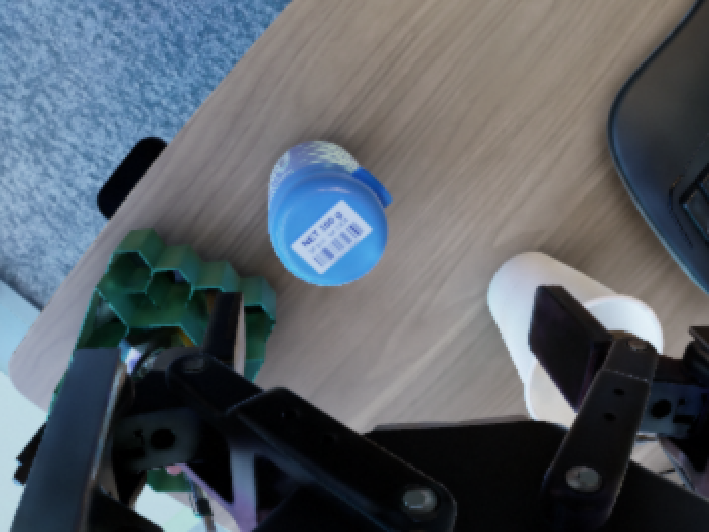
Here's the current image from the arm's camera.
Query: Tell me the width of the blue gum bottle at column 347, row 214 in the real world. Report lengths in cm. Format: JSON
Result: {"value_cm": 5.5}
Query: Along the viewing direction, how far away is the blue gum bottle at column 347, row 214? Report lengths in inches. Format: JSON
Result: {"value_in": 9.7}
